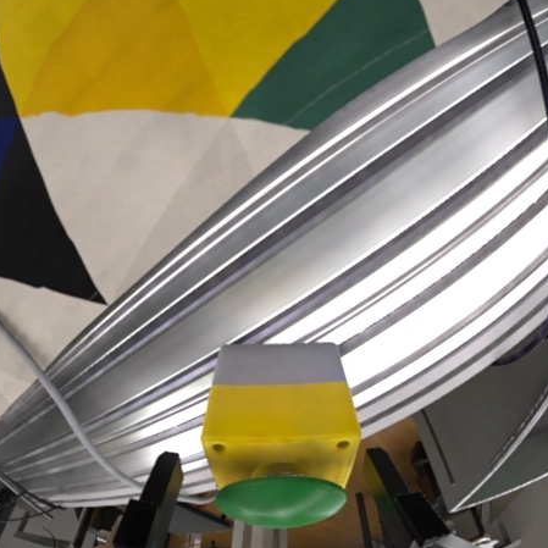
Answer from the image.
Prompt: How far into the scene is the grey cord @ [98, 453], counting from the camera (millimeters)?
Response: 206 millimeters

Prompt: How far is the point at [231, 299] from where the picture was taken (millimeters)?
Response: 165 millimeters

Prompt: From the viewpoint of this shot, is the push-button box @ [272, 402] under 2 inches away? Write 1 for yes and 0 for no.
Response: 0

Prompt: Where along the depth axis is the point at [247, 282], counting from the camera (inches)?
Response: 6.3 inches

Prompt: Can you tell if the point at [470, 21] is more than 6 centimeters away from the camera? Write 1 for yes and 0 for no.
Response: 1

